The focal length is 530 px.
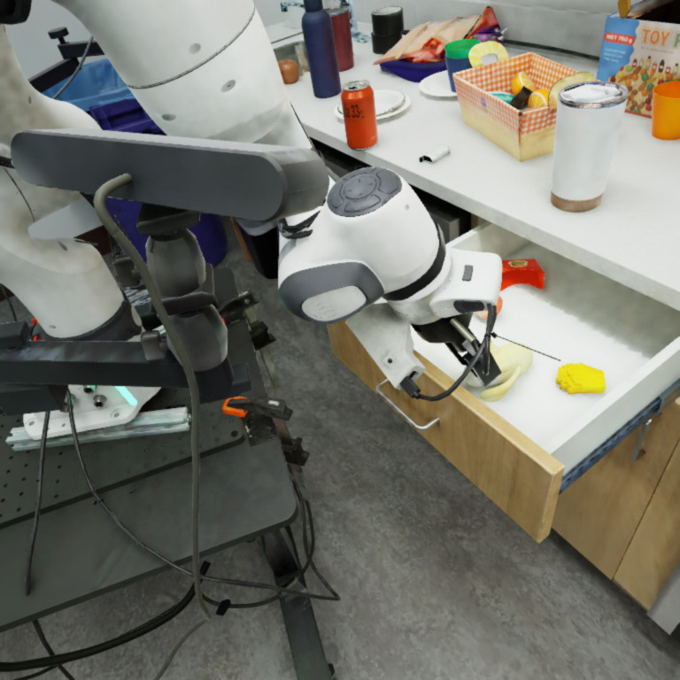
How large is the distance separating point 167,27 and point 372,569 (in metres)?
1.278

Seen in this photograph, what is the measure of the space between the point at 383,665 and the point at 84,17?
1275mm

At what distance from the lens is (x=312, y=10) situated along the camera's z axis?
4.025 ft

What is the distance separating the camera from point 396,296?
561 mm

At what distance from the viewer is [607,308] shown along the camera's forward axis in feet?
2.857

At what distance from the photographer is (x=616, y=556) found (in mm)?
1072

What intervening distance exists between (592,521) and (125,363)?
105.8 centimetres

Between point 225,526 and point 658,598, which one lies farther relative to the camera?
point 658,598

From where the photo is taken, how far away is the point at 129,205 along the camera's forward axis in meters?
2.111

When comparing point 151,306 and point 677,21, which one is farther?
point 677,21

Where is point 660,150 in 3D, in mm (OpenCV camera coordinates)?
(548, -324, 899)

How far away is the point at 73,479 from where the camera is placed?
733 millimetres

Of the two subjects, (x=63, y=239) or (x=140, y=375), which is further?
(x=63, y=239)

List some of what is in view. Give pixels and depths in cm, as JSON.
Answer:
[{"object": "bag", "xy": [426, 48], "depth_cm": 133.7}, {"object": "red soda can", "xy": [361, 127], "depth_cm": 104.5}, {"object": "white tumbler", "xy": [582, 142], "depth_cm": 72.5}, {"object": "yellow toy", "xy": [596, 382], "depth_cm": 73.9}]

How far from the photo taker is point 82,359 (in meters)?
0.341

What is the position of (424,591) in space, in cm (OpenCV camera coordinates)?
(20.4, 60.6, 127.0)

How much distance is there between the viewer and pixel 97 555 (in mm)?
655

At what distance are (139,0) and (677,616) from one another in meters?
1.212
